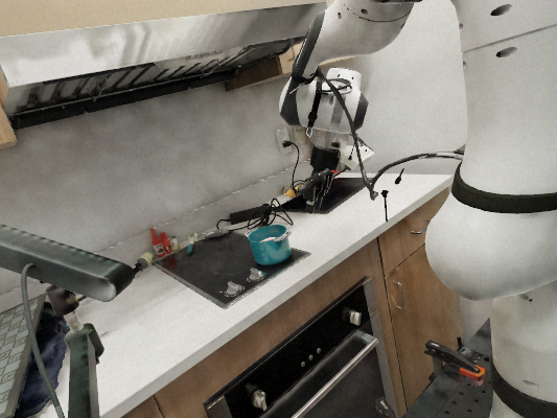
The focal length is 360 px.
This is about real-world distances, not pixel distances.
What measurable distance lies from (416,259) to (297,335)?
0.59 metres

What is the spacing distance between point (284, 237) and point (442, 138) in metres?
0.83

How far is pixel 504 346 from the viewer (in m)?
0.43

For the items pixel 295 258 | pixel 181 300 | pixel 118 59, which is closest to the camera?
pixel 118 59

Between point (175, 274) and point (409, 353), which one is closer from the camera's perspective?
point (175, 274)

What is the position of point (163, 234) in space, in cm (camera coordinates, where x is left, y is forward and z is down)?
(41.3, 127.9, 9.2)

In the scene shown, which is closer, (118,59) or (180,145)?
(118,59)

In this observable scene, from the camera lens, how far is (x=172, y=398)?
0.74 metres

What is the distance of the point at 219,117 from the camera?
1.43 meters

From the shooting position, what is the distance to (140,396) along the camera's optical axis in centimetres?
67.6

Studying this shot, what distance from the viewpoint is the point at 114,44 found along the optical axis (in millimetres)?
627

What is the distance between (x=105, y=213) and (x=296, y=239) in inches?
25.42

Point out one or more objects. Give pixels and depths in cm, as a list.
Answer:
- blue pot [277, 252]: 98.9 cm

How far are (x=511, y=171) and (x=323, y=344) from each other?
0.77 meters

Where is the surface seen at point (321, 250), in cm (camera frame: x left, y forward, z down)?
(-12.2, 103.9, 11.8)

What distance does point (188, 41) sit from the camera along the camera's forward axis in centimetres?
71.2

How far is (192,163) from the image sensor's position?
1.38m

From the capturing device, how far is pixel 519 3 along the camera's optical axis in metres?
0.30
